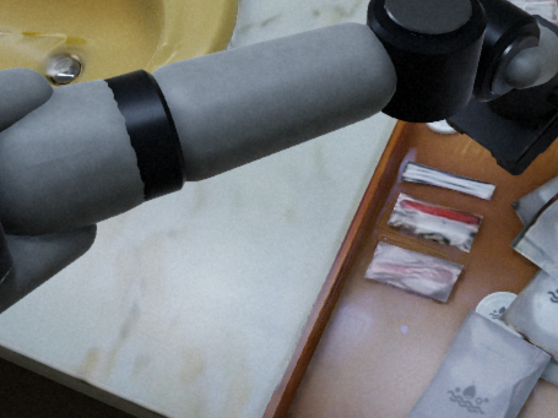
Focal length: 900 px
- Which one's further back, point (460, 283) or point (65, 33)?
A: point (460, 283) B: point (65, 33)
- B
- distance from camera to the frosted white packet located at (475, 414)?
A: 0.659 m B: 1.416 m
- A
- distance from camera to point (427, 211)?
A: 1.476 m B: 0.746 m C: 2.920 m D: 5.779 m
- B
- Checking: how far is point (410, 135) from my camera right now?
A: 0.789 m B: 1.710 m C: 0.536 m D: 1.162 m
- A
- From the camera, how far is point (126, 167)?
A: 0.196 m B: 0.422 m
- B
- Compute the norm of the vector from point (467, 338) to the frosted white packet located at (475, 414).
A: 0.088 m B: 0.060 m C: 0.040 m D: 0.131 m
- B
